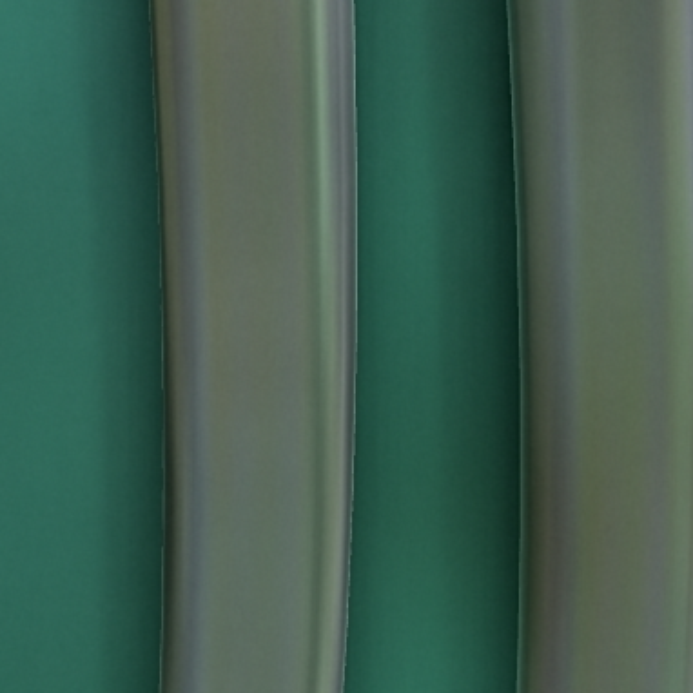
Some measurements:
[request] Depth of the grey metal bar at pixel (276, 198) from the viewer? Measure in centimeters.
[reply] 21.3
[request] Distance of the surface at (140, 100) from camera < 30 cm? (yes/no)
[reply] Yes
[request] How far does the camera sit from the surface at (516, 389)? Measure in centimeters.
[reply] 24.2
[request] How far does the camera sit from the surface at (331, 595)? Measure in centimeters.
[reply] 23.3
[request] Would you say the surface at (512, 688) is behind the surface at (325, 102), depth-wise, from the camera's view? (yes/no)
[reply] Yes
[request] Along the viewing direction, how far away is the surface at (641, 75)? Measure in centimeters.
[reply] 21.1
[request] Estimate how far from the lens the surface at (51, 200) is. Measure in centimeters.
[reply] 22.9
